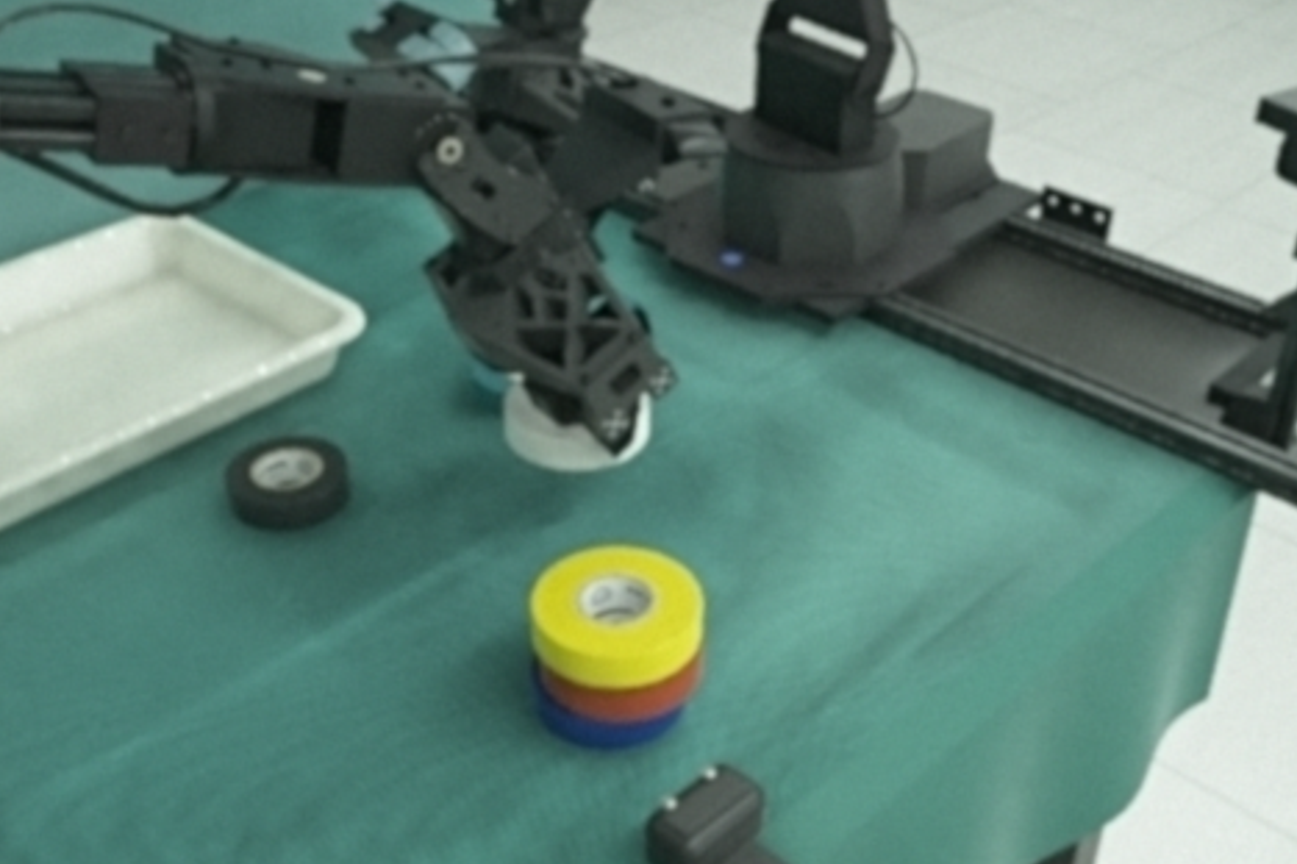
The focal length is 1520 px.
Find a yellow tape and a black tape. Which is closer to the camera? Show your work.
Yellow tape: at (642, 584), depth ~ 69.9 cm
Black tape: at (243, 493), depth ~ 81.8 cm
Comparison: 69.9 < 81.8
Closer to the camera: yellow tape
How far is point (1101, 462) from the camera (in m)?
0.91
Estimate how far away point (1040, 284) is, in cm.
109.4
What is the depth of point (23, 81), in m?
0.55
